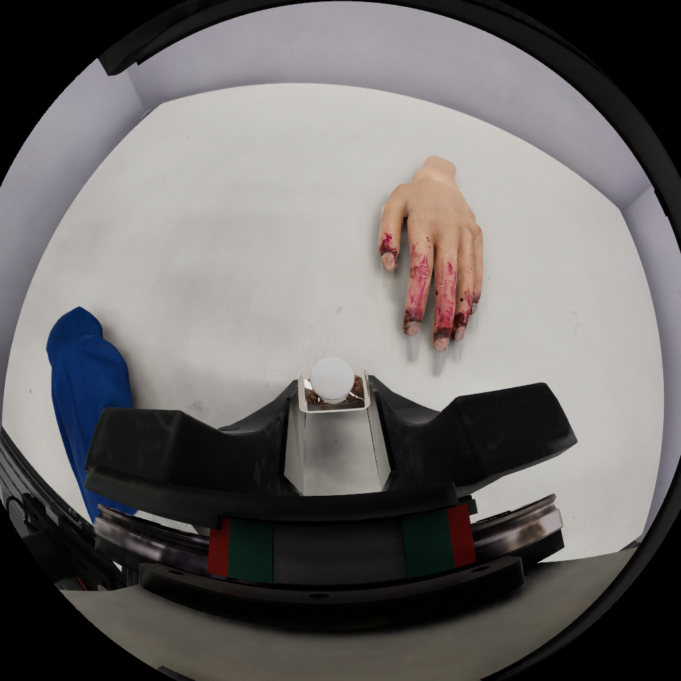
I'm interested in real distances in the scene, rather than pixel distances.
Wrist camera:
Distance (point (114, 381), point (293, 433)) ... 14.8 centimetres.
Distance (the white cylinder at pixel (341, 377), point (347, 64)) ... 51.9 centimetres.
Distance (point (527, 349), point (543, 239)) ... 15.6 centimetres.
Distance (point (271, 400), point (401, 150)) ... 30.8 centimetres.
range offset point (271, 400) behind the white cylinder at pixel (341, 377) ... 8.5 centimetres.
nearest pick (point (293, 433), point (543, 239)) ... Point (293, 433).
